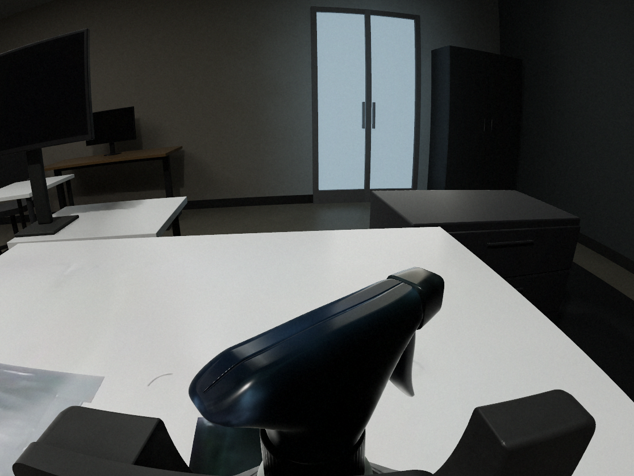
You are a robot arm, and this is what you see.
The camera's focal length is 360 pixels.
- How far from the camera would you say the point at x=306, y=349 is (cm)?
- It's 7.6 centimetres away.
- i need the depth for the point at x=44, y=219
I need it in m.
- I'd say 0.952 metres.
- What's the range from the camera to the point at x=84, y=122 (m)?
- Maybe 0.844 metres.
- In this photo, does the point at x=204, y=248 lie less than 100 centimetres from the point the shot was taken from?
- yes
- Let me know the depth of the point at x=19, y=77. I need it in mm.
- Estimated at 750 millimetres.
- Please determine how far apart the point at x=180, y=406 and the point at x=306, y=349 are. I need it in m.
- They're about 0.353 metres apart.
